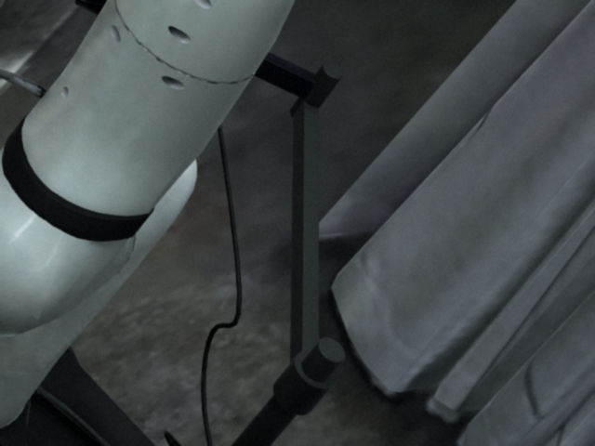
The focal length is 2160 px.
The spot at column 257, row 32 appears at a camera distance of 1.40 meters.
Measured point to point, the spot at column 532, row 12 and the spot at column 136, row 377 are 0.81 meters apart.
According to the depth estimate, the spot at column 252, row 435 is 1.96 meters from the camera.
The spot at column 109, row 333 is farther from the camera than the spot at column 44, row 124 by 1.74 meters.
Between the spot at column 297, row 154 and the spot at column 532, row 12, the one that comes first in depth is the spot at column 297, row 154.
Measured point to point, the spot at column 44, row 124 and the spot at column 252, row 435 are 0.56 meters apart.
